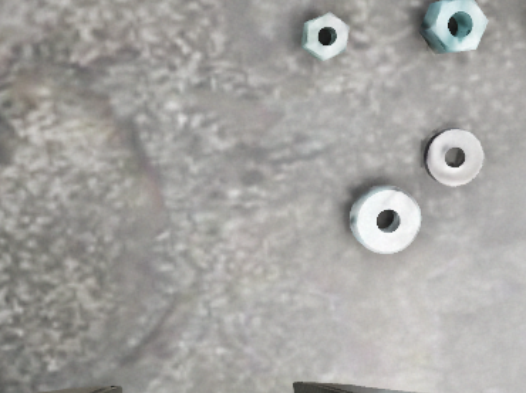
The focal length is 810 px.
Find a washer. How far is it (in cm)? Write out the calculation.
Pixel: (387, 236)
Opposite edges: (361, 194), (410, 243)
Size in the image = √((410 - 361)² + (243 - 194)²) = 69 px
True size ≈ 2.3 cm
Distance = focal length · true size / size in the image = 810 · 2.3 / 69 = 27.0 cm
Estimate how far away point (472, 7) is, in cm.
24.6
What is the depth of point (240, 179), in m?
0.262
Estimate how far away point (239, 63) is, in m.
0.258
